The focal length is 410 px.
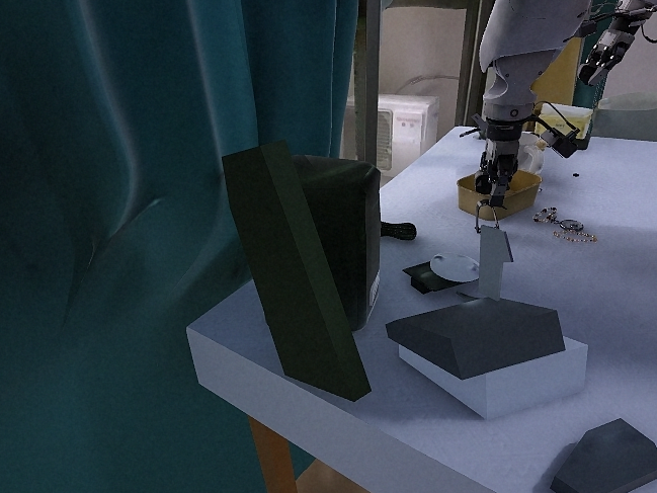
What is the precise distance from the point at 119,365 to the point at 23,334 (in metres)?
0.191

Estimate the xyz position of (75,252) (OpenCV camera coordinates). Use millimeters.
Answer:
(-267, 6, 420)

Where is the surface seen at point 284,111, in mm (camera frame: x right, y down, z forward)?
(-69, -212, 645)

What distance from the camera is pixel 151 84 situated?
1.413 ft

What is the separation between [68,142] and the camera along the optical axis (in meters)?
0.376

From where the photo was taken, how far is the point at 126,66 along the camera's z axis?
0.408m

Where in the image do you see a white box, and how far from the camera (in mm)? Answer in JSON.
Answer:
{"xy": [559, 372], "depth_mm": 481}

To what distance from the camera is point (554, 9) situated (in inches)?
19.79

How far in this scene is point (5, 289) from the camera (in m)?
0.356

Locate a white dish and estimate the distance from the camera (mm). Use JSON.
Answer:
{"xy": [459, 264], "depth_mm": 661}

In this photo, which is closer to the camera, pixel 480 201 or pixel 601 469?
pixel 601 469

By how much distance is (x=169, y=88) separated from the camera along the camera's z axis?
43.9 centimetres

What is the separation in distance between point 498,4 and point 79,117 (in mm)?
532

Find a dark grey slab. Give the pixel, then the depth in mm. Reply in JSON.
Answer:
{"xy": [613, 445], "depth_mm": 422}

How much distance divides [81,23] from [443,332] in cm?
44.2

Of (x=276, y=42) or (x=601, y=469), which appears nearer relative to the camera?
(x=601, y=469)

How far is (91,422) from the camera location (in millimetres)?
549

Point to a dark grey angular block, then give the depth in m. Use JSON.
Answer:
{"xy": [531, 332], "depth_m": 0.459}

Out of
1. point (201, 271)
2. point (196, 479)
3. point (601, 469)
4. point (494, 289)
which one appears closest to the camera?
point (601, 469)

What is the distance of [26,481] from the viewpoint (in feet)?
1.614

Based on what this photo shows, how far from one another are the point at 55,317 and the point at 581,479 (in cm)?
54.0
